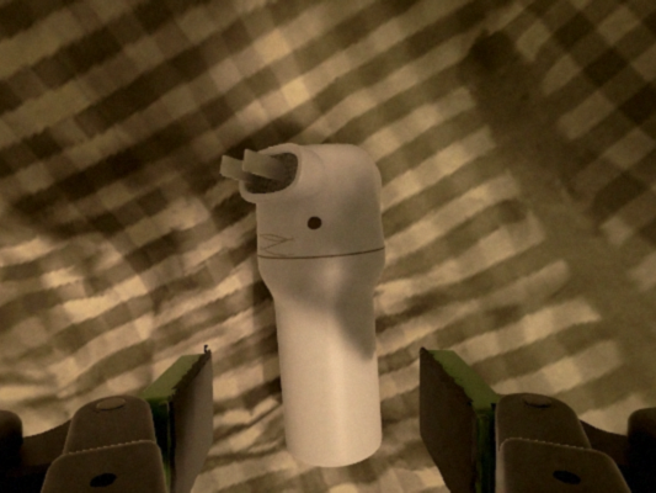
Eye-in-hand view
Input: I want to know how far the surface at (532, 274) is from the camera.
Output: From the lens, the surface at (532, 274) is about 0.168 meters away.
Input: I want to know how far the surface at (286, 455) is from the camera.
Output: From the lens, the surface at (286, 455) is about 0.179 meters away.
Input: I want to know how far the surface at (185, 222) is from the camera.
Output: From the lens, the surface at (185, 222) is about 0.189 meters away.
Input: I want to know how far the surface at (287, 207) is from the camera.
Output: From the lens, the surface at (287, 207) is about 0.134 meters away.
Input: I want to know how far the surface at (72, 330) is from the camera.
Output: From the lens, the surface at (72, 330) is about 0.186 meters away.
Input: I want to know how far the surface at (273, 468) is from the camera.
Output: From the lens, the surface at (273, 468) is about 0.178 meters away.
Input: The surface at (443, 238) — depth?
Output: From where the picture was taken, the surface at (443, 238) is about 0.176 meters away.
